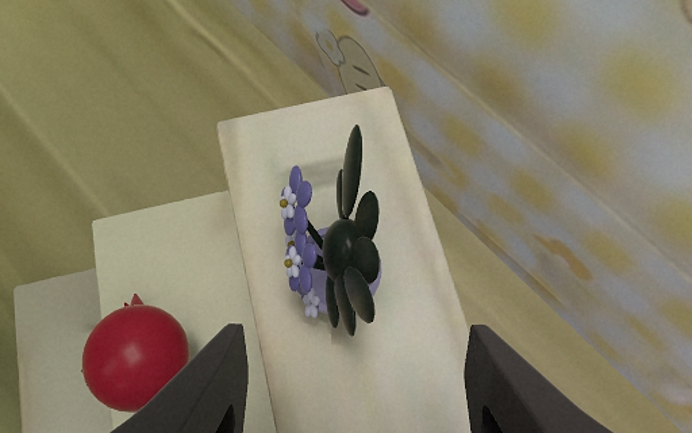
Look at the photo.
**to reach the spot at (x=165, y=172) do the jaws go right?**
No.

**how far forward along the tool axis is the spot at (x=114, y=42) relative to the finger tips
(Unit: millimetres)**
334 millimetres.

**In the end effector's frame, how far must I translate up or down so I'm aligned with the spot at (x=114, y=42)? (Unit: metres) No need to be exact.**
Down by 0.03 metres.

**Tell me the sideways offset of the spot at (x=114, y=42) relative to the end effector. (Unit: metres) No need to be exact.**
Left by 0.17 metres.

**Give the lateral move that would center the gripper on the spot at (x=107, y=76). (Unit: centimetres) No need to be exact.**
Left by 17 centimetres.

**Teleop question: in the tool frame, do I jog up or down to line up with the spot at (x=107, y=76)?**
Down.

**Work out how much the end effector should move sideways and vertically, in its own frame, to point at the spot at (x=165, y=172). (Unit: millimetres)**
Left by 121 millimetres; down by 92 millimetres.

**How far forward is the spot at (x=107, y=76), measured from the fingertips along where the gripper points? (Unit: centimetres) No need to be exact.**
31 centimetres.

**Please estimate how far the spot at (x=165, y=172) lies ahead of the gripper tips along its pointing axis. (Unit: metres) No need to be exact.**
0.25 metres.

